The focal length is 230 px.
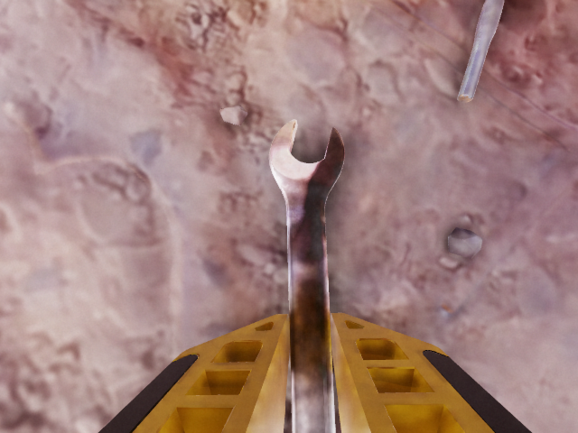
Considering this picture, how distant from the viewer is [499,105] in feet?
0.321

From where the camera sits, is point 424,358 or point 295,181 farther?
point 295,181

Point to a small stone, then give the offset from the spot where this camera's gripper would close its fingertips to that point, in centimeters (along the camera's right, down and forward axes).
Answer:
[468, 240], offset (6.5, -3.3, 0.0)

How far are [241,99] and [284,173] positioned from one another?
5.0 centimetres

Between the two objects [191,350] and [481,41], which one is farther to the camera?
[481,41]

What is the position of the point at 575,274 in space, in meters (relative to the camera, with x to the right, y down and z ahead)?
(0.121, 0.025, 0.089)

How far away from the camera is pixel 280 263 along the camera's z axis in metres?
0.107

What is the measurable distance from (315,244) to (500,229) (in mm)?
83

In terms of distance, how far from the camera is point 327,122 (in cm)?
10.4

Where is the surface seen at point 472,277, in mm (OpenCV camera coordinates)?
(80, 26, 95)

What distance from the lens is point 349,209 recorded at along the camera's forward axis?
98mm

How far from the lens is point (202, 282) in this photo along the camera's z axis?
102 mm

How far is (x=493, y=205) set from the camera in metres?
0.095

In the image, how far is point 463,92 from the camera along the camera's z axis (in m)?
0.091

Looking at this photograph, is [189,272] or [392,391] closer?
[392,391]

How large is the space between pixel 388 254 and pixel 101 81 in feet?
0.497

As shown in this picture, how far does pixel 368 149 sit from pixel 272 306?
0.083 m

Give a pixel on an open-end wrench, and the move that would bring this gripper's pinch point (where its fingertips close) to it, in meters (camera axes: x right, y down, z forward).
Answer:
(300, 183), offset (-0.004, -0.055, -0.001)

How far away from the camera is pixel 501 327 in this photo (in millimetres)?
90
